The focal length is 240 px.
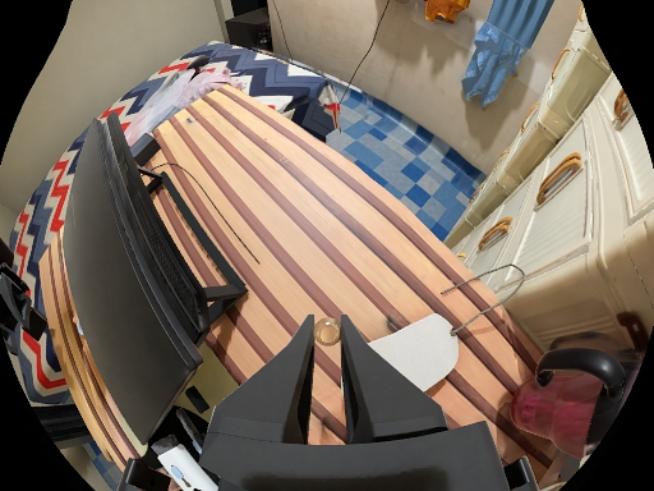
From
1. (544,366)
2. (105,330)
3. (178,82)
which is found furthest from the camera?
(178,82)

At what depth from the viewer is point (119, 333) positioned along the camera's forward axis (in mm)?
130

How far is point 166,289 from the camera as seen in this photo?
126 mm

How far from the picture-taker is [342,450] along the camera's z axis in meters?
0.04

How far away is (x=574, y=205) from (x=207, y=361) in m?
0.45

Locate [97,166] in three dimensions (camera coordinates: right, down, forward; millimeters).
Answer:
(-221, -76, 151)

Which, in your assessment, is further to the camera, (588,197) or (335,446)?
(588,197)

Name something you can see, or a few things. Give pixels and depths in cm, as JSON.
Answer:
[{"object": "black laptop", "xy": [150, 347], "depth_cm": 11.1}]

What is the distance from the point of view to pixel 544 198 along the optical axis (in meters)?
0.27

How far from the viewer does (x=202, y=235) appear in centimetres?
25.5

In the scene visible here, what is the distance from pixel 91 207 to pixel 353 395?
266mm

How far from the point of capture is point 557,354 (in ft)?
0.38

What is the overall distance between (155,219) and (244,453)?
0.486 feet

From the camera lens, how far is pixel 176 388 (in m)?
0.10

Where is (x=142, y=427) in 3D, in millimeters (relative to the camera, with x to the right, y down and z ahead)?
(-177, 175, 138)

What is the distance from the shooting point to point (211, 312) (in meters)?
0.22

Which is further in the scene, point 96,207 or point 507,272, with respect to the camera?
point 507,272

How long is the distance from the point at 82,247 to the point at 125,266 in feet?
0.47
